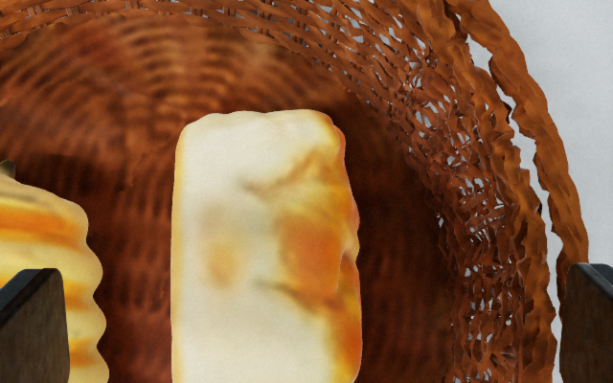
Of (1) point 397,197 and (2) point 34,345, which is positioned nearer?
(2) point 34,345

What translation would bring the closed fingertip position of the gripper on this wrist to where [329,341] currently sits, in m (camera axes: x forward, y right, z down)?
(0.044, 0.004, 0.019)

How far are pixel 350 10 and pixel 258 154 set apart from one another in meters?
0.061

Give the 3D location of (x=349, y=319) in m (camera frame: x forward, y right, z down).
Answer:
(0.187, 0.011, 0.033)

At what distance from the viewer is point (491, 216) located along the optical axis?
19.8 centimetres

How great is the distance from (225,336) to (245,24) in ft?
0.361

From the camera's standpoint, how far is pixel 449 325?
0.233 m

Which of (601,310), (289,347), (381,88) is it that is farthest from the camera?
(381,88)

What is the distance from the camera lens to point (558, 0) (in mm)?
251

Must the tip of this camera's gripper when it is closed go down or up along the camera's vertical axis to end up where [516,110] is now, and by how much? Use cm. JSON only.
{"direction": "up", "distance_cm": 3.8}

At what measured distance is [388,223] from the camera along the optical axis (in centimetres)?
23.8

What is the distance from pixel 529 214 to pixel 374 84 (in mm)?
78

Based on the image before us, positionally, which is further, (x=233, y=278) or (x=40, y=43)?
(x=40, y=43)

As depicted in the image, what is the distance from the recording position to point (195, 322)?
0.588 feet

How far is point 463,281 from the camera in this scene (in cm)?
22.7

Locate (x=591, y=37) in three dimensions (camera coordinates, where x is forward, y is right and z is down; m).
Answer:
(0.250, 0.097, -0.052)

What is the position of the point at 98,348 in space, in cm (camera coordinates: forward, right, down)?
(23.3, -6.6, 5.0)

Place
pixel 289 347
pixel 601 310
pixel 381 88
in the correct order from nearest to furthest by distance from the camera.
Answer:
pixel 601 310 < pixel 289 347 < pixel 381 88

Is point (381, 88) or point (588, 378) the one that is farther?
point (381, 88)

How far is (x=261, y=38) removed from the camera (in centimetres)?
24.2

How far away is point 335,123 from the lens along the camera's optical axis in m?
0.240

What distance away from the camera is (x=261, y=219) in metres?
0.183

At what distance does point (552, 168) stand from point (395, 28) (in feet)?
0.200

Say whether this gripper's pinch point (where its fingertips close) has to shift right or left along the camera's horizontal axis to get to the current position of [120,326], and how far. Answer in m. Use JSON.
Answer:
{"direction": "left", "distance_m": 0.061}

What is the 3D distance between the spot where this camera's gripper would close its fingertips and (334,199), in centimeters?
5.5

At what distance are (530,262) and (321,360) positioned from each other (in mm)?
56
